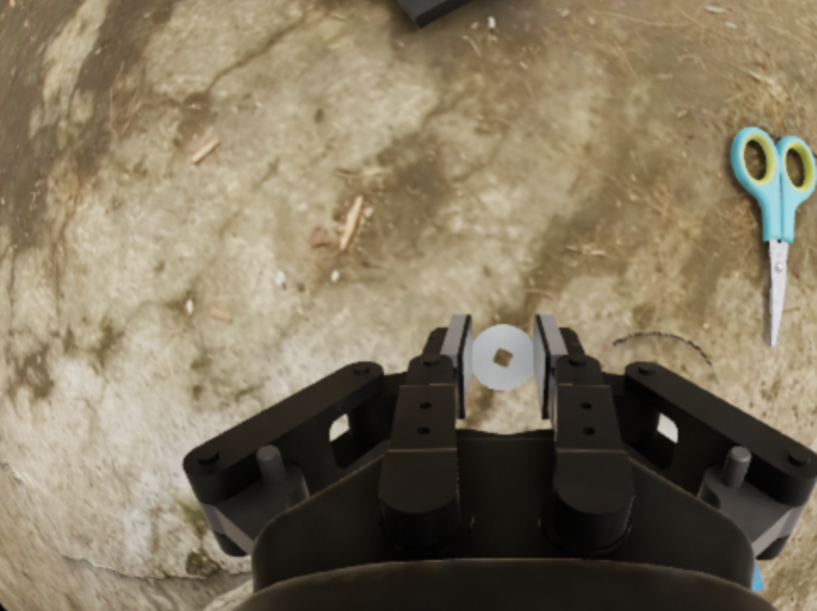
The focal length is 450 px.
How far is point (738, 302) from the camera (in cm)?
21.2
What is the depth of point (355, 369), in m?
0.112
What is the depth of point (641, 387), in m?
0.103
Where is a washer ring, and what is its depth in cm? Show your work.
Pixel: (483, 357)
Opposite edges: (502, 324), (502, 390)
Apparent span = 390 − 324 = 66 px
Real span ≈ 2.5 cm
Depth = focal length × real span / apparent span = 450 × 2.5 / 66 = 17.0 cm
